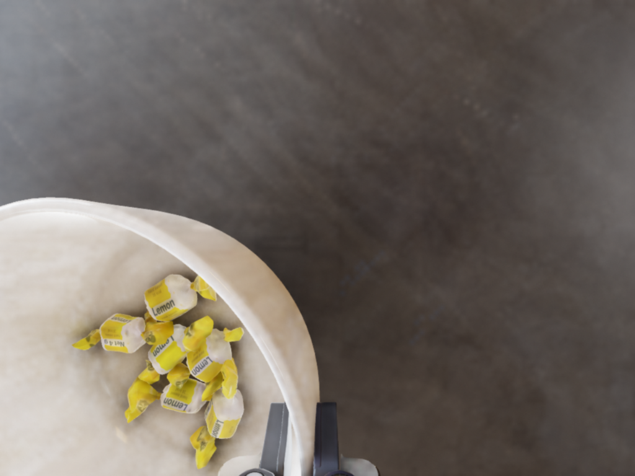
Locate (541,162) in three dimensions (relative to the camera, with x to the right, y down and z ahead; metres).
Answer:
(0.095, -0.032, 0.211)

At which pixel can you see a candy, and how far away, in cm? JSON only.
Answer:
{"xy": [173, 294], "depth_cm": 21.4}

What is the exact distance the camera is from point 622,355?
0.217 metres

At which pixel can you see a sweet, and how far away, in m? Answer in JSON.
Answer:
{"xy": [219, 410], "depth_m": 0.214}

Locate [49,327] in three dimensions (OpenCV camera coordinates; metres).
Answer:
(-0.123, 0.041, 0.229)

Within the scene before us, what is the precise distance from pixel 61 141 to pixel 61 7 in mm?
71

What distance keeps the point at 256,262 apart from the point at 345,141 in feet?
0.274

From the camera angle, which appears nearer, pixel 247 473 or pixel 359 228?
pixel 247 473

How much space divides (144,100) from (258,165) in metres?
0.072

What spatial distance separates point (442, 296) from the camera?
0.774 ft

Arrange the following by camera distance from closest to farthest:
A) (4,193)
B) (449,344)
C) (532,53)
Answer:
(532,53)
(449,344)
(4,193)

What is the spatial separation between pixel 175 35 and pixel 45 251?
0.125 metres

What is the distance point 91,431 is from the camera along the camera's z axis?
23.9cm

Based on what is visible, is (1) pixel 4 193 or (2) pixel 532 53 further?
(1) pixel 4 193

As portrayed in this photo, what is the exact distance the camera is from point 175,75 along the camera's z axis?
255 mm

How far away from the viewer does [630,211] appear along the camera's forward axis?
20.5 cm

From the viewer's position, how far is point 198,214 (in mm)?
268

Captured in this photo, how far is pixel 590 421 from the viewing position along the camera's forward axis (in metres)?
0.226

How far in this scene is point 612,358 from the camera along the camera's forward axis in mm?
218
